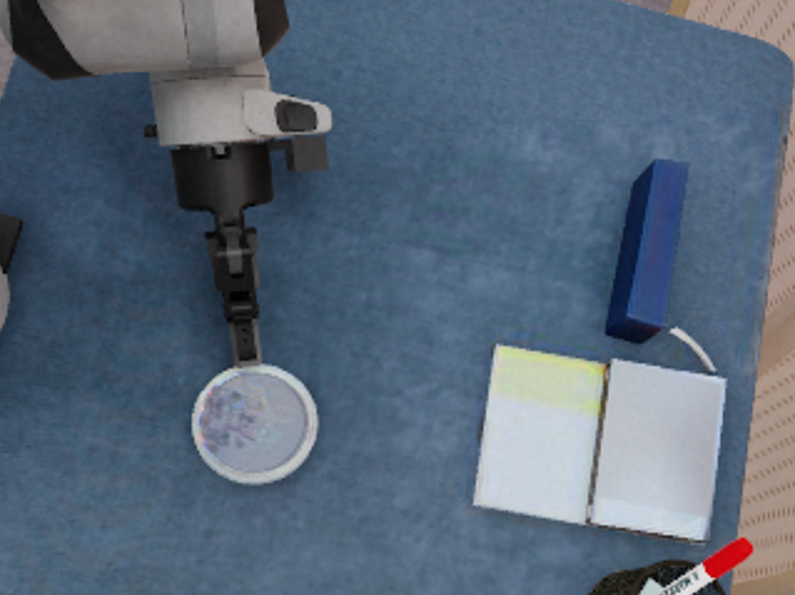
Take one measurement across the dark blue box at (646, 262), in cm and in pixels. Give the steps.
True size ≈ 17.1 cm
Endpoints: (633, 343), (663, 159)
Size in the image = sqrt((663 - 633)^2 + (343 - 159)^2) = 186 px
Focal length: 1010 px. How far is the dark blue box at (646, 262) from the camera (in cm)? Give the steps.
Depth = focal length * true size / size in the image = 1010 * 17.1 / 186 = 92.9 cm
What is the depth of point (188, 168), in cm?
75.5
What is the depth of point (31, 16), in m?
0.604
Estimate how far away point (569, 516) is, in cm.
86.6
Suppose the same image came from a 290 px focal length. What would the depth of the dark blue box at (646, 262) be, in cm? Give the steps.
Depth = focal length * true size / size in the image = 290 * 17.1 / 186 = 26.7 cm
